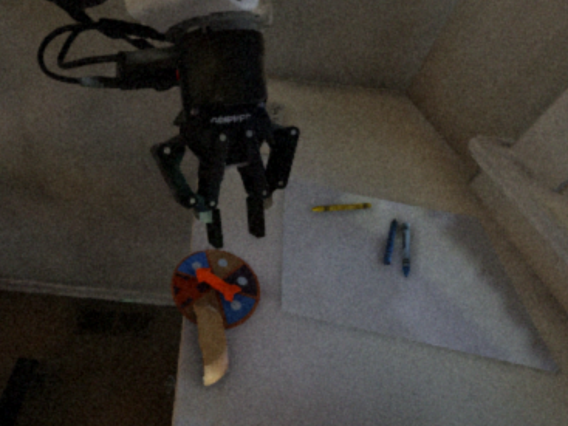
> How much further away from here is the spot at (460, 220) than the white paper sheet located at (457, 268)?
0.072 m
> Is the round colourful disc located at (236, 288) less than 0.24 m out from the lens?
no
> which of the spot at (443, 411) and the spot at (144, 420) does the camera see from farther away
the spot at (144, 420)
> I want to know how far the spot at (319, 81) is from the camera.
0.783 m
